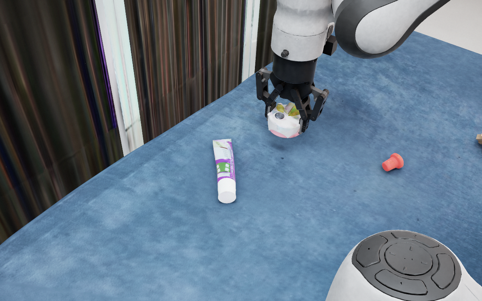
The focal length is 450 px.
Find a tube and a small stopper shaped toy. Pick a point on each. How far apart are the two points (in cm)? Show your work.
Tube: at (224, 170), depth ≈ 81.6 cm
Small stopper shaped toy: at (389, 163), depth ≈ 86.7 cm
Offset across the image ≈ 31.6 cm
Depth offset = 86.7 − 81.6 = 5.1 cm
Straight-line distance = √(offset across the image² + depth offset²) = √(31.6² + 5.1²) = 32.0 cm
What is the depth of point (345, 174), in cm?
86.8
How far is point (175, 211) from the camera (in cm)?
78.1
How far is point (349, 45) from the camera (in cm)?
62.4
